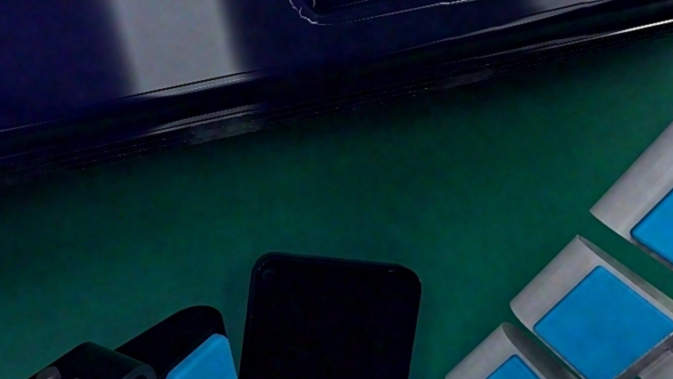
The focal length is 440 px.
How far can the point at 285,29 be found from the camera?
87mm

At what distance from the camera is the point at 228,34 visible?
8.5 centimetres

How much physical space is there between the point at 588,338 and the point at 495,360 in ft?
0.084

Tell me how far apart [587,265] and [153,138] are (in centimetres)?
10.8

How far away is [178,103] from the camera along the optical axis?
0.085 m

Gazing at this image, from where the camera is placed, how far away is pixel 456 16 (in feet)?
0.308

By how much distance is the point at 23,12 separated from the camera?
0.078 metres

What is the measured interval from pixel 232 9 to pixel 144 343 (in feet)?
0.252

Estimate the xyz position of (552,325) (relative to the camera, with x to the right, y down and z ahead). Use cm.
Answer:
(5.1, 3.2, 10.4)

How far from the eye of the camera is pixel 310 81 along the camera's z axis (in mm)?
93

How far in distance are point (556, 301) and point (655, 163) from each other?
37 millimetres

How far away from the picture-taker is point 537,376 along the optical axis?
11.0cm

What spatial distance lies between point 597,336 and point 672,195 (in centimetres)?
3.5

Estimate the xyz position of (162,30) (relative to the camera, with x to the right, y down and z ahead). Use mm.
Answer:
(-33, -30, 83)

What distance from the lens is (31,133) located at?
0.081 metres

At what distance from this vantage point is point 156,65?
0.272 feet

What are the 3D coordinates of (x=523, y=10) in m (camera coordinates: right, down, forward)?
(0.040, -0.038, 0.097)

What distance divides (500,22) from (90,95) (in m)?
0.084
